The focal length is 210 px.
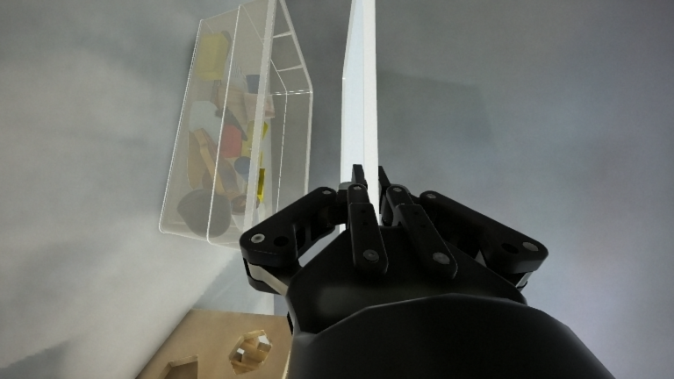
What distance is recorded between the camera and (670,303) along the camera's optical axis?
0.44 meters

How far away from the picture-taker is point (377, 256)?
0.246ft

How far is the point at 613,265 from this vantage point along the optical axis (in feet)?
1.46

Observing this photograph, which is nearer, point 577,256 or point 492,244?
point 492,244

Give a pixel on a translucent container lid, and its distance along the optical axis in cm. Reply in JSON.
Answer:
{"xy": [365, 33], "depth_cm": 17.0}

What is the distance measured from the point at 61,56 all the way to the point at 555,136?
713 mm

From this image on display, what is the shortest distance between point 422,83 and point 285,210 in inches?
18.85

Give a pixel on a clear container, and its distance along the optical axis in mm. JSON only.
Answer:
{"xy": [233, 124], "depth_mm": 226}

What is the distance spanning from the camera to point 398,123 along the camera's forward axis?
18.58 inches

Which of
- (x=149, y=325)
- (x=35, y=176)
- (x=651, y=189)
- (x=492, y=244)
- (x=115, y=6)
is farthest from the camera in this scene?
(x=651, y=189)

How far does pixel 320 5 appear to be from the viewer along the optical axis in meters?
0.47

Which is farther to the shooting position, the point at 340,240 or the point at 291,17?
the point at 291,17

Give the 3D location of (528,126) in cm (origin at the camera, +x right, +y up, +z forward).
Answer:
(40.2, 13.2, 44.4)

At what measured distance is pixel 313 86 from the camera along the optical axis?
48.6 centimetres

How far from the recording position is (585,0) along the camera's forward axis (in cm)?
41.7

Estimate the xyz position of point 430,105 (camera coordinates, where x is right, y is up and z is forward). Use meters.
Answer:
(0.204, 0.183, 0.462)

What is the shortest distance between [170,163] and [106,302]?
139 mm

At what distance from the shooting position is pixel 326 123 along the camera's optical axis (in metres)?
0.49

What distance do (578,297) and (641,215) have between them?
20.9 cm
